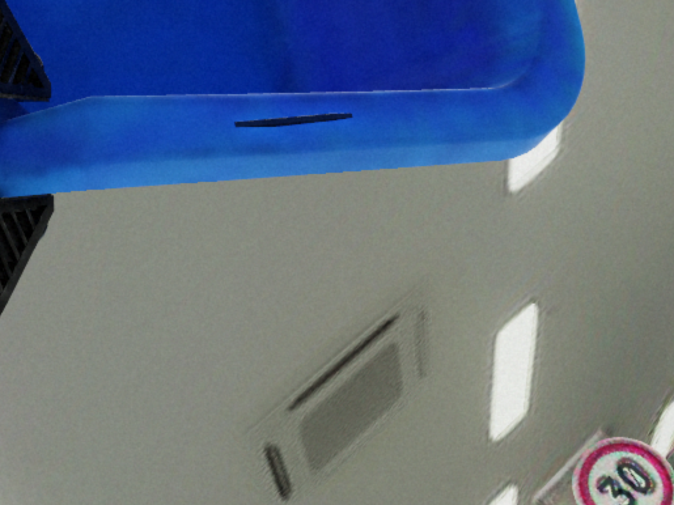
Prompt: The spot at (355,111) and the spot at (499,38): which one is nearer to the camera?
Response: spot at (355,111)

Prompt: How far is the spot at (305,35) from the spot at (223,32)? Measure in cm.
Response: 2.1

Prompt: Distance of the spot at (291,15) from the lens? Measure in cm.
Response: 29.2

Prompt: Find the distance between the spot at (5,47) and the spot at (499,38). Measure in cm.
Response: 11.0

